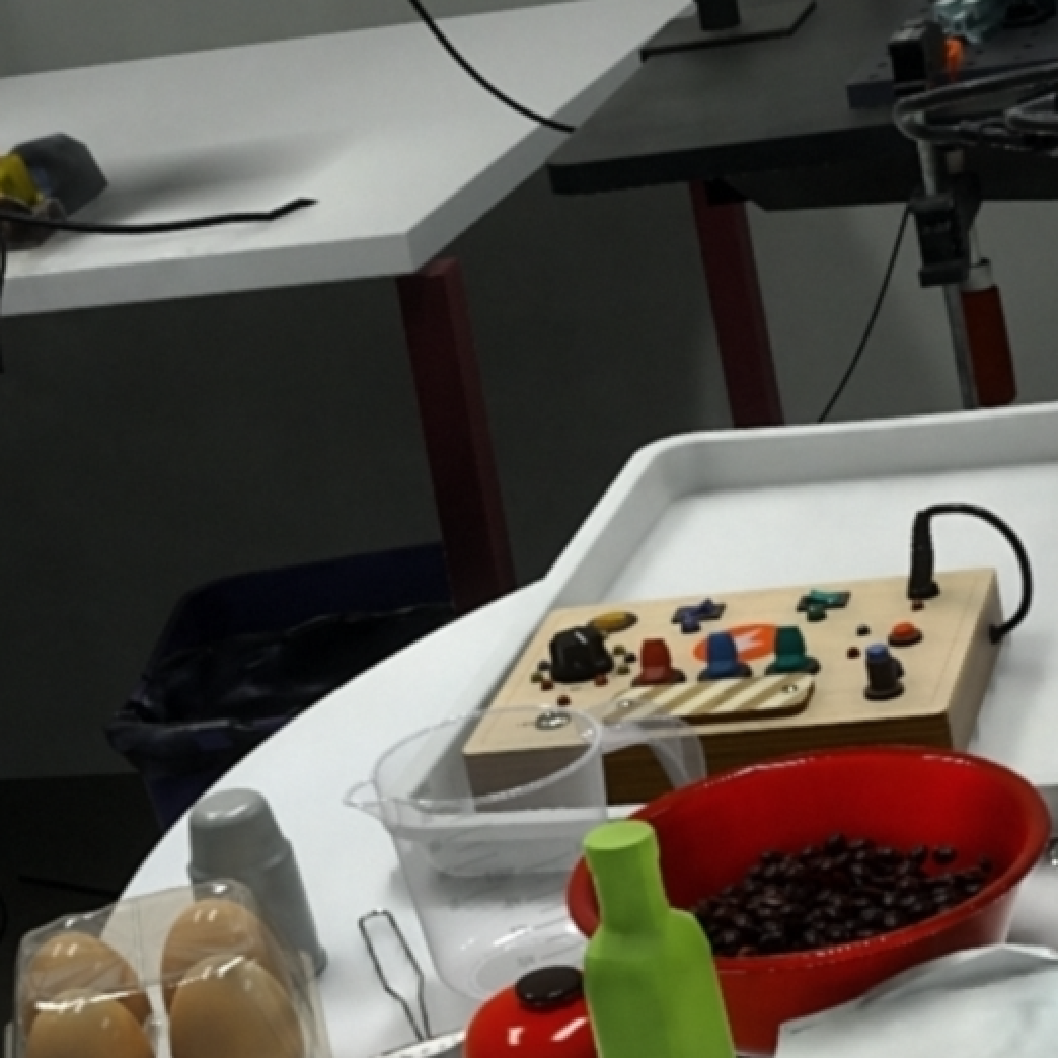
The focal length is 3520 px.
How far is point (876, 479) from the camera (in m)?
1.69
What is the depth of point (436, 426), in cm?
248.2
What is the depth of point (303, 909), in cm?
128.4
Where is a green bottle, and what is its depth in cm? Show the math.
Position in the image: (631, 1016)
Edge pixels: (591, 1029), (723, 1000)
Apparent span = √((723 − 591)² + (1029 − 1000)²) = 135 px
True span ≈ 4.3 cm
Depth = focal length × true span ÷ apparent span = 3520 × 4.3 ÷ 135 = 112.1 cm
